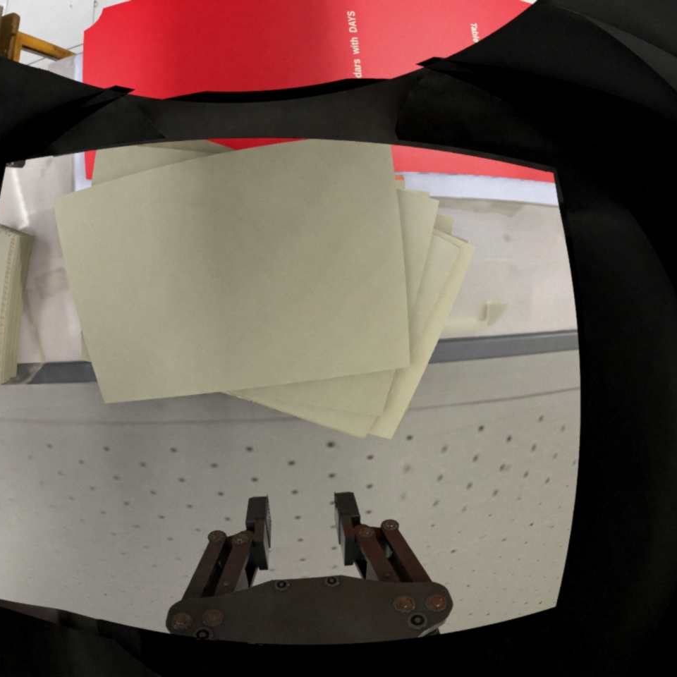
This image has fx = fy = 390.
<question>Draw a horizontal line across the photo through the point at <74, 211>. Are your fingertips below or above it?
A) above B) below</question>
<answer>B</answer>
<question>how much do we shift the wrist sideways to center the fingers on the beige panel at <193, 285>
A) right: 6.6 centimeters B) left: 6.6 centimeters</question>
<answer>B</answer>
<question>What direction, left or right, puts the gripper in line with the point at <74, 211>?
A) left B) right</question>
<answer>A</answer>
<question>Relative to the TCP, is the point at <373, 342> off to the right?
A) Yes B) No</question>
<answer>A</answer>
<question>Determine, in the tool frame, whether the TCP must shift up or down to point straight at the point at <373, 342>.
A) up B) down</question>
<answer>A</answer>
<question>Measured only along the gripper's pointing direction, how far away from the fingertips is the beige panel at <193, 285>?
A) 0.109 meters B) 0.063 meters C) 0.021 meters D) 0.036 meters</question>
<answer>A</answer>
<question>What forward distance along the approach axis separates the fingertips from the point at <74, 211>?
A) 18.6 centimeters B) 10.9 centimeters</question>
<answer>B</answer>
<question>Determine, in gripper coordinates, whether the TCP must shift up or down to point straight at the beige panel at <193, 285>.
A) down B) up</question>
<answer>B</answer>
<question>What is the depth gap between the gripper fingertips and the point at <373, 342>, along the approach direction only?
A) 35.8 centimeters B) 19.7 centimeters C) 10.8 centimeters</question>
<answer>C</answer>
